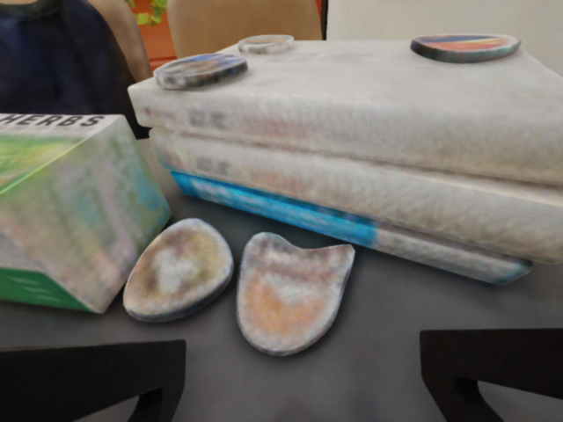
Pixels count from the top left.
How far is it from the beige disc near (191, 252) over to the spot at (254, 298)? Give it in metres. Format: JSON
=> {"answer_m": 0.05}
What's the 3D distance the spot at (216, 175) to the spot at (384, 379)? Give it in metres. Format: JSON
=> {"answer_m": 0.14}
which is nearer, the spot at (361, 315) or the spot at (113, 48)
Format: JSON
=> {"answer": "spot at (361, 315)"}
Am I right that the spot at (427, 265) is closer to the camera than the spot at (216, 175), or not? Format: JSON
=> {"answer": true}
